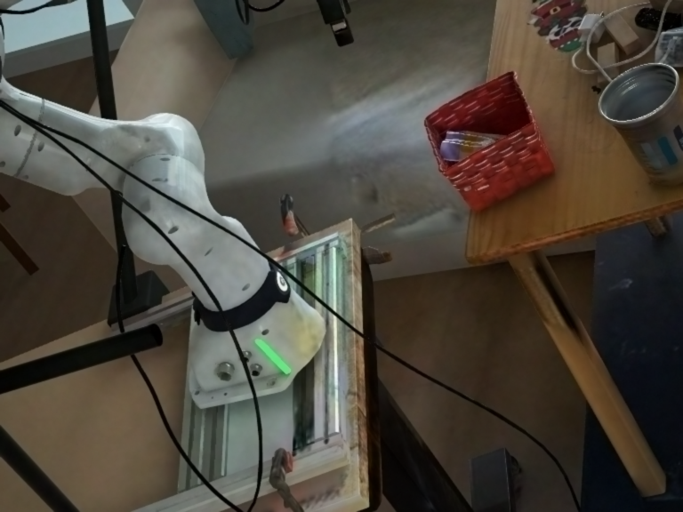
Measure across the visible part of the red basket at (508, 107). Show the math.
Physical size ~ 13.3 cm
Opposite edges: (438, 167), (536, 121)
Size in pixels = sqrt((536 - 438)**2 + (167 - 121)**2) = 108 px
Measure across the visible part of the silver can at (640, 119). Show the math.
Physical size ~ 11.8 cm
Opposite edges: (640, 65), (640, 166)
Size in pixels = 166 - 65 = 101 px
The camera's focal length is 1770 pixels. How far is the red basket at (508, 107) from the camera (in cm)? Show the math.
Depth = focal length * physical size / size in pixels = 1770 * 13.3 / 108 = 218.0 cm
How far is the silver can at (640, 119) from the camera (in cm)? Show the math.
Depth = focal length * physical size / size in pixels = 1770 * 11.8 / 101 = 206.8 cm
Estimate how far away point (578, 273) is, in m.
3.50
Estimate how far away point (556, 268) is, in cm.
354.4
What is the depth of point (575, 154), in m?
2.22
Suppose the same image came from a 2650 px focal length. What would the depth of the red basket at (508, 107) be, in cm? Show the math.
Depth = focal length * physical size / size in pixels = 2650 * 13.3 / 108 = 326.3 cm
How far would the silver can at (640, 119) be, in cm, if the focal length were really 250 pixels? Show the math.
Depth = focal length * physical size / size in pixels = 250 * 11.8 / 101 = 29.2 cm
